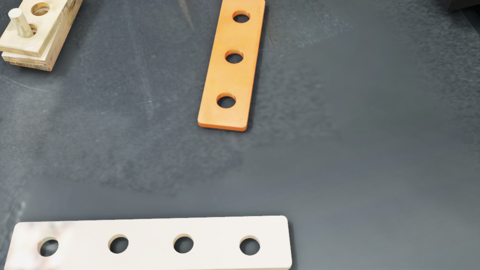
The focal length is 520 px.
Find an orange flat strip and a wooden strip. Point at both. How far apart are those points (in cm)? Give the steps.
Orange flat strip: at (243, 43), depth ≈ 35.2 cm
Wooden strip: at (32, 60), depth ≈ 33.4 cm
Difference in the image plane ≈ 13.5 cm
Depth difference = 35.2 − 33.4 = 1.8 cm
Distance = √(difference in the image plane² + depth difference²) = √(13.5² + 1.8²) = 13.6 cm
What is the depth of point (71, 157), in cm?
31.3
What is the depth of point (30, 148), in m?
0.316
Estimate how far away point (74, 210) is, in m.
0.295
